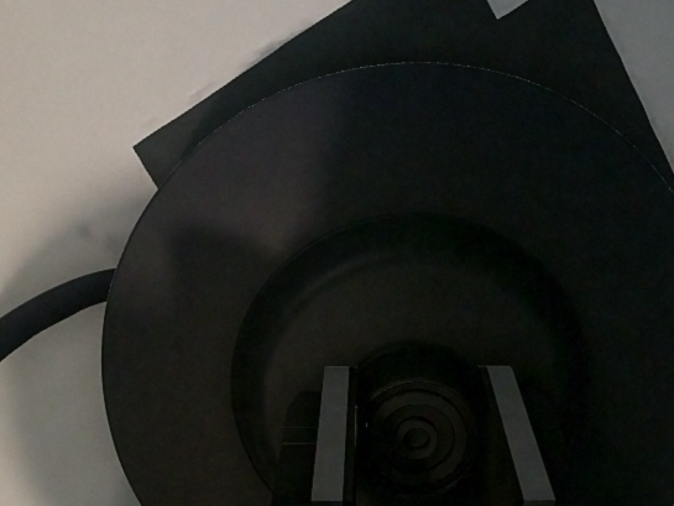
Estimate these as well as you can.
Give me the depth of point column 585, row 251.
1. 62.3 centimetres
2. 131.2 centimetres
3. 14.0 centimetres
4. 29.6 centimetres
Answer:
3
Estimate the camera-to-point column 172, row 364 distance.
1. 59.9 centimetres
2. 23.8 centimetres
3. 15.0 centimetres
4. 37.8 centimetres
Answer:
3
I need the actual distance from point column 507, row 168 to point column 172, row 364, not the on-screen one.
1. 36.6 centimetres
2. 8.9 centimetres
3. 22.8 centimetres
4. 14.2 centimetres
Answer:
2
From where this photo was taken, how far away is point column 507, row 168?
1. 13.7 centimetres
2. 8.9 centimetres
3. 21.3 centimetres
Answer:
1
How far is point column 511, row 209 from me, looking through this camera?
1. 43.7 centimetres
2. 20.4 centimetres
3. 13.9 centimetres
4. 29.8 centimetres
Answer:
3
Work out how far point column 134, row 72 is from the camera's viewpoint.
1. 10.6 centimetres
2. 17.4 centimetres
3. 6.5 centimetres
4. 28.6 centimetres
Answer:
2
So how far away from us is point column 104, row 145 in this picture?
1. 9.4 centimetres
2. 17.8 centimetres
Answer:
2
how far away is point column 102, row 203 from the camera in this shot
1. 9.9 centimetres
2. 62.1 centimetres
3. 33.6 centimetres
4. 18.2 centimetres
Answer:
4
